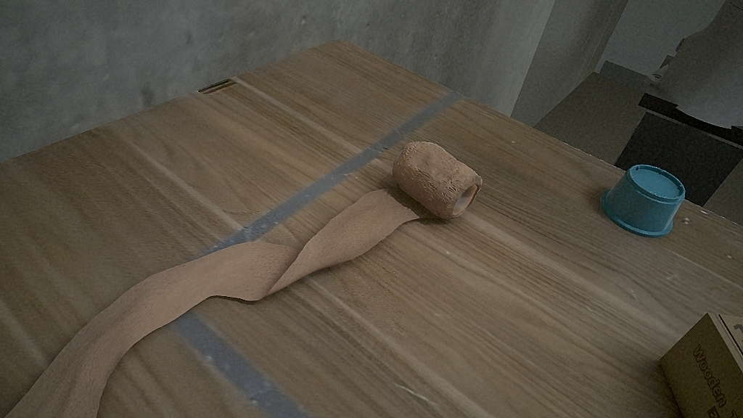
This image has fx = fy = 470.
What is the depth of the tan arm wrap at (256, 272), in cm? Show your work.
Physical size ≈ 37.2 cm
Edges: (13, 408), (458, 160)
Apparent size = √((458 - 13)² + (408 - 160)²) = 509 px
Distance = focal length · physical size / apparent size = 470 · 37.2 / 509 = 34.3 cm
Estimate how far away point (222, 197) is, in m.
0.447
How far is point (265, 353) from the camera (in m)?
0.336
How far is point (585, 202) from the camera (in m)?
0.518
